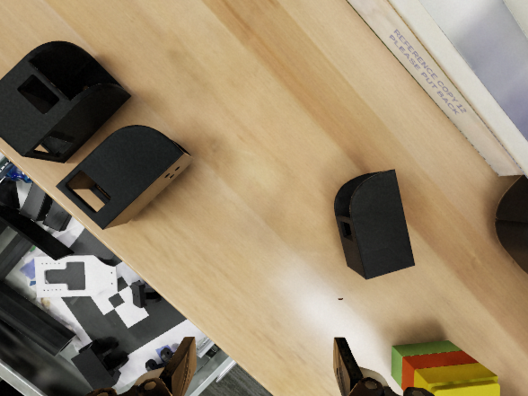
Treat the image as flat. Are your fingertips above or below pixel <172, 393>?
Above.
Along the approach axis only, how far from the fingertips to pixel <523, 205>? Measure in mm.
Around 77 mm.
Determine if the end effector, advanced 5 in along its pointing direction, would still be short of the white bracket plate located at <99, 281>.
Yes.
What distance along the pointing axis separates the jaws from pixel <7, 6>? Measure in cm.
Around 7.4 cm.
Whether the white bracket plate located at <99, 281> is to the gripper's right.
No.
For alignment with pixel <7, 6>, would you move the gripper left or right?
Left.
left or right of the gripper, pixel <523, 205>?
Right.
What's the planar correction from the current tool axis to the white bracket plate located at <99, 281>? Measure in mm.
290 mm to the left / 68 mm down.
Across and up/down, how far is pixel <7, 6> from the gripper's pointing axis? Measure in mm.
209 mm to the left / 243 mm up.
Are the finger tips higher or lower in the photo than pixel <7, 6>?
Lower.
